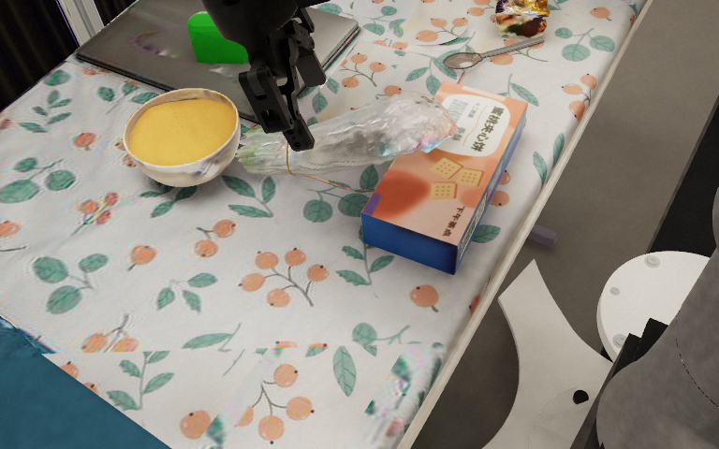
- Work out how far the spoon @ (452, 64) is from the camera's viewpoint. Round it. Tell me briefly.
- Estimated at 80 cm.
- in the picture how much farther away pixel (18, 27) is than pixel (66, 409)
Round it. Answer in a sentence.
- Pixel (18, 27) is 38 cm farther back.
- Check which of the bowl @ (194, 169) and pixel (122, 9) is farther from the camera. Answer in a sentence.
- It would be pixel (122, 9).
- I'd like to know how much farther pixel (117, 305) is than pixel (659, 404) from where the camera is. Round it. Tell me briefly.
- 19 cm.
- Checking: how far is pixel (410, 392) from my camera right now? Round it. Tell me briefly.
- About 54 cm from the camera.
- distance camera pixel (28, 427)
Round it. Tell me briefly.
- Roughly 54 cm.
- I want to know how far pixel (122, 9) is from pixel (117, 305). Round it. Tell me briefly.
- roughly 67 cm
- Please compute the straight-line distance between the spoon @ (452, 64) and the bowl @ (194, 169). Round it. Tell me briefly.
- Straight line: 34 cm.
